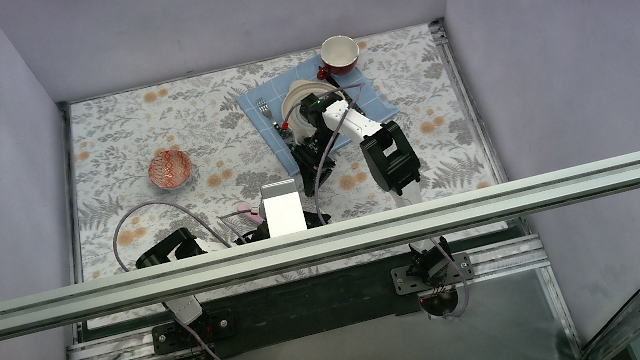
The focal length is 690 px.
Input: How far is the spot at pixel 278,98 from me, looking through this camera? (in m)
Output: The depth is 2.01 m.
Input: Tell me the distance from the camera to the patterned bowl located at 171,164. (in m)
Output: About 1.91 m.
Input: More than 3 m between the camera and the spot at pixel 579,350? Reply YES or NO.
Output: NO
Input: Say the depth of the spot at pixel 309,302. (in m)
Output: That's 1.72 m.
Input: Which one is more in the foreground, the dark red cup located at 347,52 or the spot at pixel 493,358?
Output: That would be the spot at pixel 493,358.
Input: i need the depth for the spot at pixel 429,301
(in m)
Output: I'd estimate 1.78 m.
